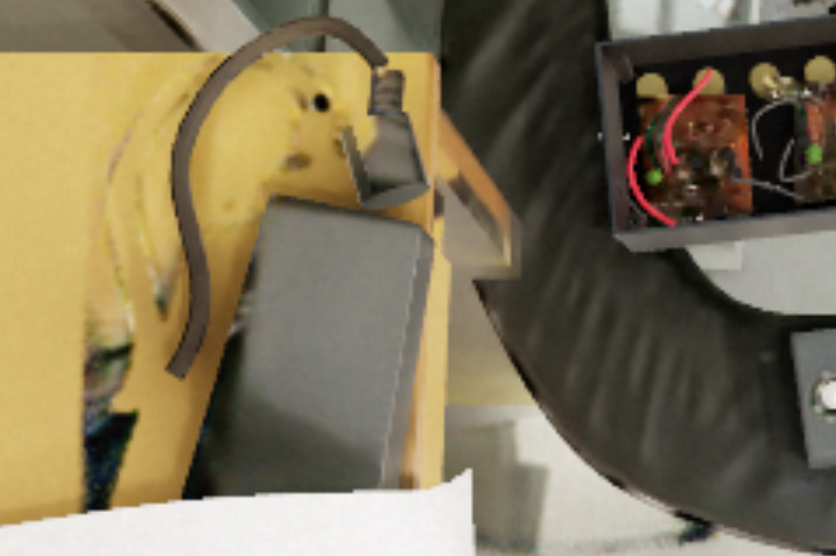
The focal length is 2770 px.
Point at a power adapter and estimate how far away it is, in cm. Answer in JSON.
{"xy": [292, 382], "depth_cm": 97.4}
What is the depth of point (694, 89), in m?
1.279
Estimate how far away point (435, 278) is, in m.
1.086
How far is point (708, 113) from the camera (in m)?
1.287
